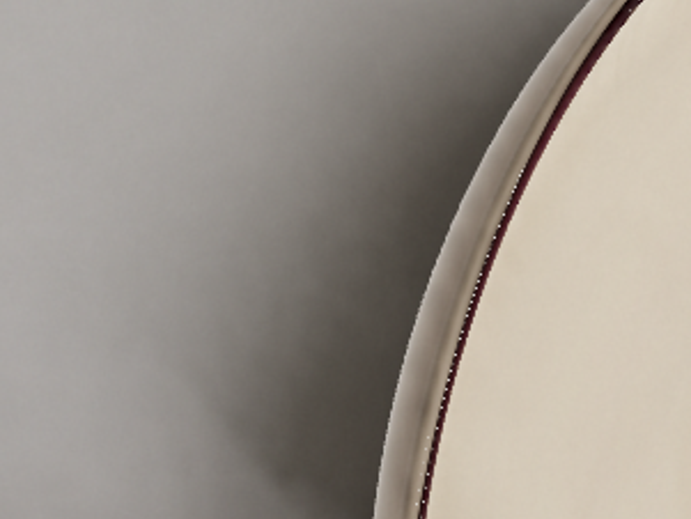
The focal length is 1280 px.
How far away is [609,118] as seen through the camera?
17.5 cm

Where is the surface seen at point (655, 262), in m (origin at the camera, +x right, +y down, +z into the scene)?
(0.045, 0.001, 0.185)

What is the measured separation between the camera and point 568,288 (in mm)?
176

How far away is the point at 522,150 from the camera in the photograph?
0.137m

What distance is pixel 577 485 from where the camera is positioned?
0.182m

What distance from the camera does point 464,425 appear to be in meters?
0.167

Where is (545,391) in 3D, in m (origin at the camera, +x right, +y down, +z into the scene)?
(0.028, 0.018, 0.176)

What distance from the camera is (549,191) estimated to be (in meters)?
0.170

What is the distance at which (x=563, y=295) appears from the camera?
0.578 feet

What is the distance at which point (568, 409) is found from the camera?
179 mm

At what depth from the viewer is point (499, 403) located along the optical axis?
0.562 ft

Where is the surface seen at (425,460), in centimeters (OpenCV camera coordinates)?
(0.8, 2.1, 13.4)

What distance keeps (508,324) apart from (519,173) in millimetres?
38
